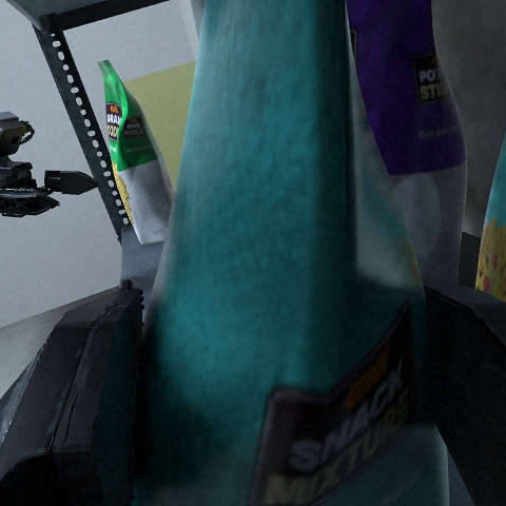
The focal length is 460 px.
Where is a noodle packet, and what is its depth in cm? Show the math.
Location: (141, 156)
Endpoints: (110, 159), (157, 142)
Span in the image = √((157 - 110)² + (159 - 142)²) = 50 px
Actual span ≈ 7.7 cm
Depth = focal length · actual span / span in the image = 460 · 7.7 / 50 = 70.8 cm
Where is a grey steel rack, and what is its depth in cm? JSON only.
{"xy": [93, 160], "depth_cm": 82.7}
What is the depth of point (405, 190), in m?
0.315
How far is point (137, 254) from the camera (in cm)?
70.4
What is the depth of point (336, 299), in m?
0.046
